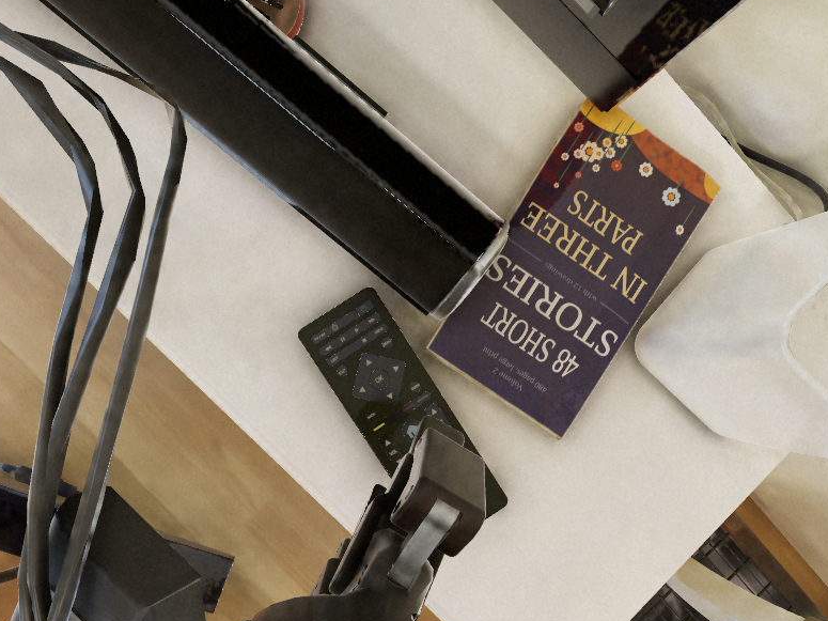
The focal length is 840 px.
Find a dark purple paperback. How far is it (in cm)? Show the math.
Position in the image: (591, 273)
Endpoints: (490, 395), (656, 136)
Span in the image = √((656 - 490)² + (395 - 136)²) = 308 px
Real span ≈ 19.1 cm
Distance = focal length · real span / span in the image = 840 · 19.1 / 308 = 52.1 cm
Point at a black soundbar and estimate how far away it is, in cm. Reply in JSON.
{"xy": [192, 33], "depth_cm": 42.2}
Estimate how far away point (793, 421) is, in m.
0.428
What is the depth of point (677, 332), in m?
0.480
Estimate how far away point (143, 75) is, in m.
0.448
